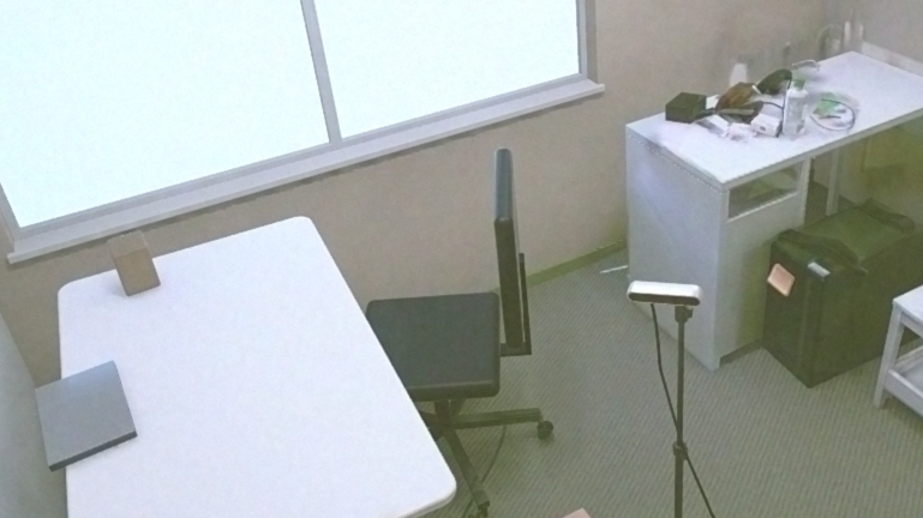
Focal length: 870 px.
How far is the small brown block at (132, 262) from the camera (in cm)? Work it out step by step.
Physical size ≈ 15.9 cm
Endpoints: (123, 235), (143, 291)
Size in pixels = sqrt((143 - 123)^2 + (291 - 235)^2) = 59 px
Depth = focal length * physical size / size in pixels = 870 * 15.9 / 59 = 234.5 cm
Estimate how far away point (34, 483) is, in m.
2.257
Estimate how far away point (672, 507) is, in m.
2.559
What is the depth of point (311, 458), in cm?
179.4
